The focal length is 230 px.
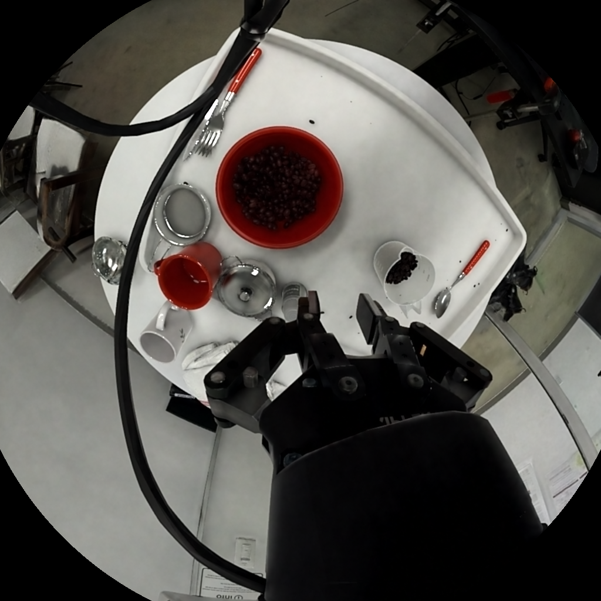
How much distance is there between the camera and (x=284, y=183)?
299 mm

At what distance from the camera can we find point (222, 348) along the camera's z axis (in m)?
0.43

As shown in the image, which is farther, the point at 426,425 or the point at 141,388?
the point at 141,388

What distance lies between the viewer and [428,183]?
301mm

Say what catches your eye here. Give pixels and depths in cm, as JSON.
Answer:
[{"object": "clear container", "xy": [407, 292], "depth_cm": 34.4}, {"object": "red mug", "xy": [191, 265], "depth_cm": 37.3}, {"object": "white mug", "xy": [175, 318], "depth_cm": 39.1}, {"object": "steel colander", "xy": [111, 259], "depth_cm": 35.4}, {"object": "small steel pan", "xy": [183, 228], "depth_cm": 33.8}]

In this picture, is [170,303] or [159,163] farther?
[170,303]

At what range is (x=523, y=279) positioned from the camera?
990mm

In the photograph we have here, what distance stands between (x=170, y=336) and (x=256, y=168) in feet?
1.00

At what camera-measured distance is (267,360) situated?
110 mm

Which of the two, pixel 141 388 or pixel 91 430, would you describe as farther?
pixel 141 388

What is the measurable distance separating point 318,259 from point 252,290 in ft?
0.39

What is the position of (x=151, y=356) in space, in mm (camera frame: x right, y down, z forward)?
(-289, 109, 376)

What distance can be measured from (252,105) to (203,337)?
446 millimetres

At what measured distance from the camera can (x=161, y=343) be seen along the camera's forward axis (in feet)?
1.35

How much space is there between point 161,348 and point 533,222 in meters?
2.06

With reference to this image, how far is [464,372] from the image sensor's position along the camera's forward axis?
87 millimetres

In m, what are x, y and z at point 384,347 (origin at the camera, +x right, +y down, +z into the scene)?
(0.041, 0.023, 0.107)

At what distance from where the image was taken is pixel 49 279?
58.6cm
